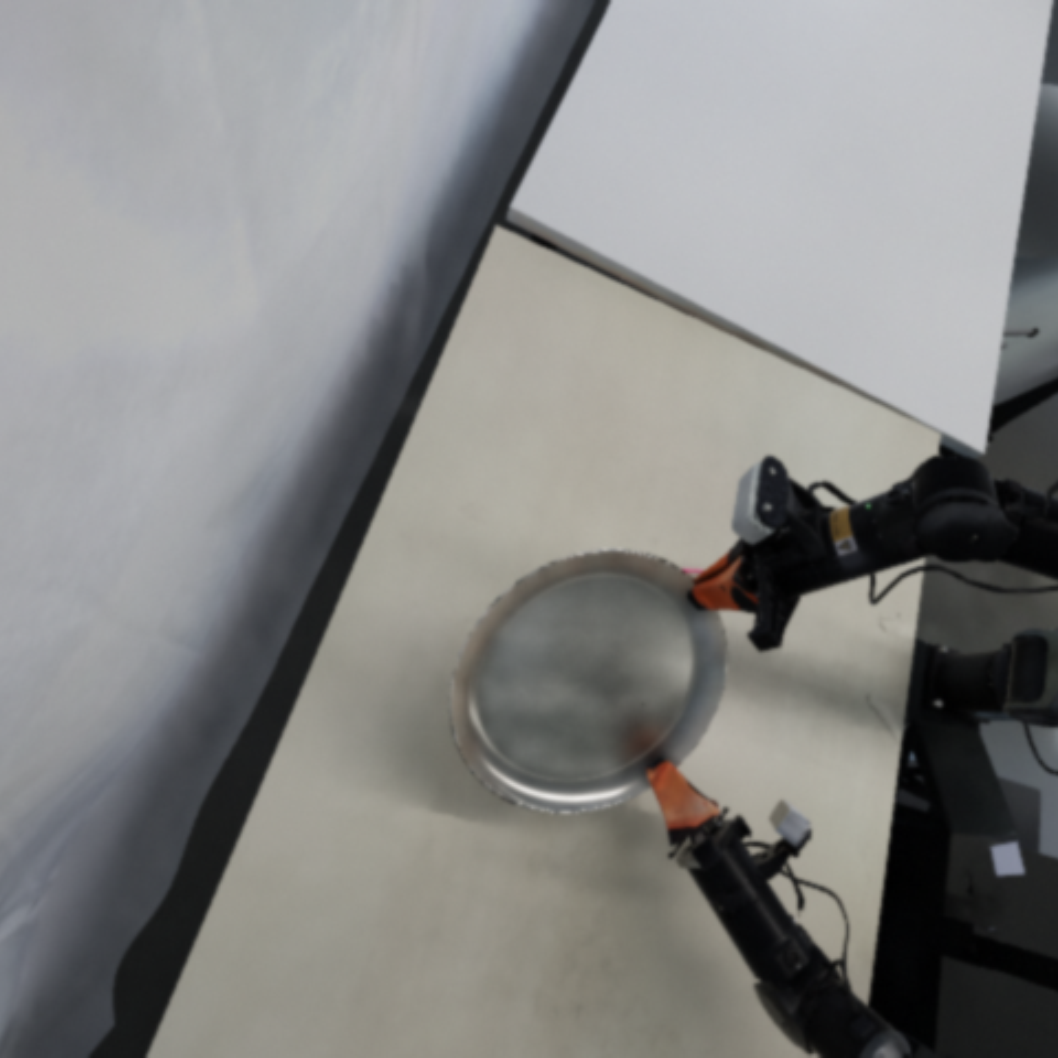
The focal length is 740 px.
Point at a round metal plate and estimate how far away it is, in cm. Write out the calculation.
Pixel: (594, 638)
Opposite edges: (471, 771), (691, 601)
Apparent size = √((691 - 471)² + (771 - 601)²) = 278 px
True size ≈ 24.7 cm
Depth = focal length × true size / apparent size = 740 × 24.7 / 278 = 65.7 cm
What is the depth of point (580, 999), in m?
0.736
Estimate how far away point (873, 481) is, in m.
1.026
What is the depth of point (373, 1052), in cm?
67.1
